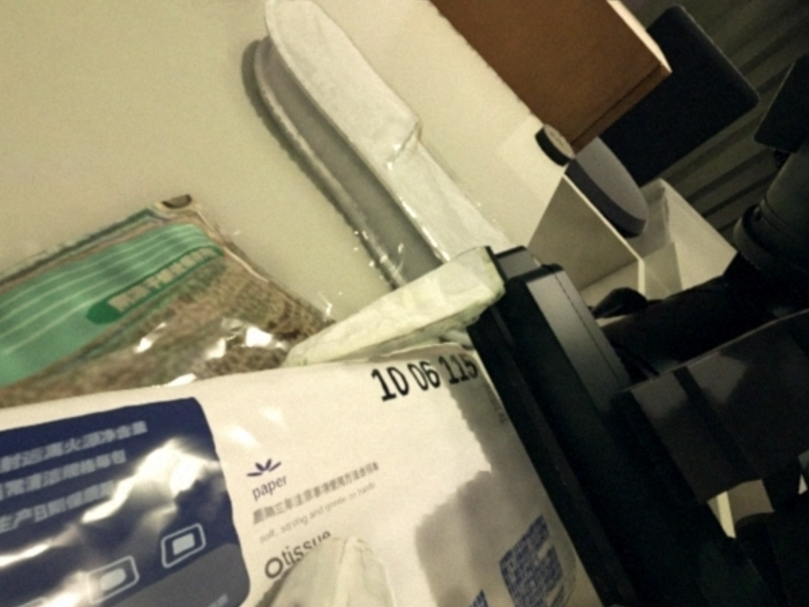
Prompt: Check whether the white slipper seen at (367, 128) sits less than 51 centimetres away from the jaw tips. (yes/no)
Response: yes

